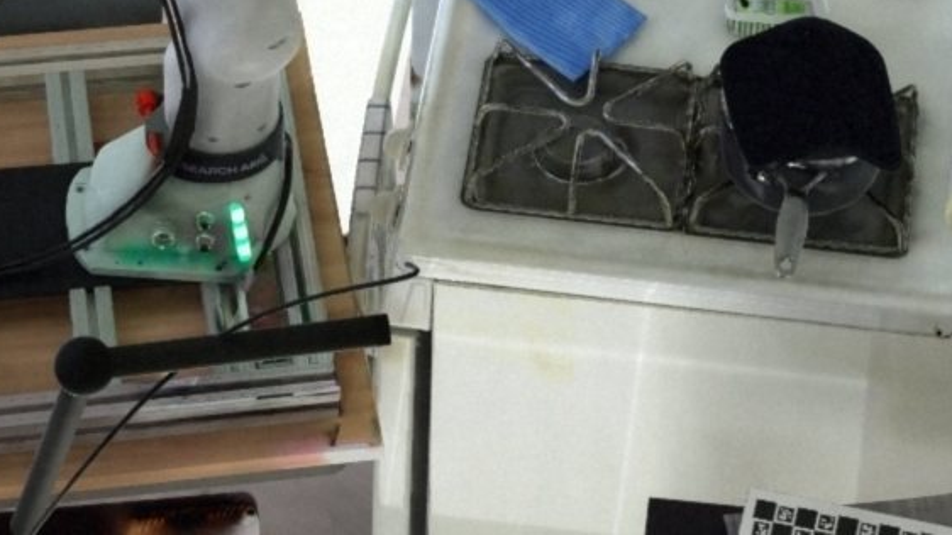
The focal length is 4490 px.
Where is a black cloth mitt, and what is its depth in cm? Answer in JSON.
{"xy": [808, 60], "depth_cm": 433.7}
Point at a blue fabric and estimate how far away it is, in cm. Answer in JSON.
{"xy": [583, 7], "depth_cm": 461.9}
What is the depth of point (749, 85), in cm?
435.4
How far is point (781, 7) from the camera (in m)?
4.603
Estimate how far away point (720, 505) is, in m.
4.375
